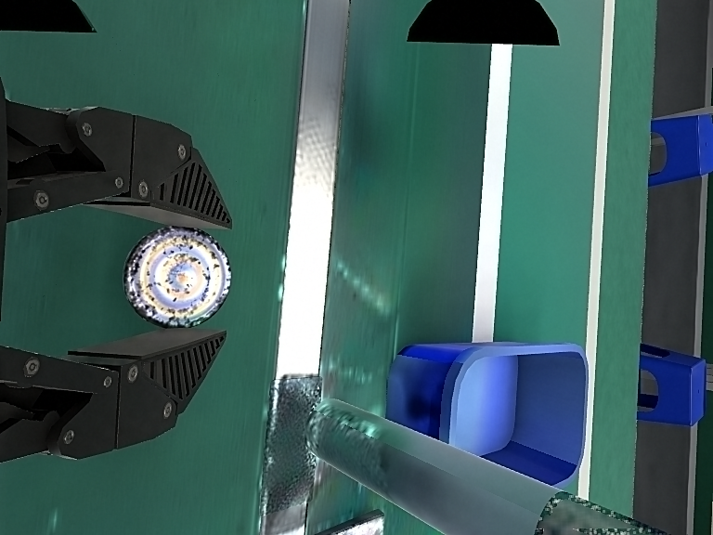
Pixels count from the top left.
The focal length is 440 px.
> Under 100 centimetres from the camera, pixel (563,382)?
yes
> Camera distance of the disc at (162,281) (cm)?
19.3 centimetres
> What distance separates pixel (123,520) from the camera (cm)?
24.6 centimetres
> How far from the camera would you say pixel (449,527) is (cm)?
21.8 centimetres
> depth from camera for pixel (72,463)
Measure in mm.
230 millimetres
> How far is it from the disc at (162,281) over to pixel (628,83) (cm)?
80.9 centimetres
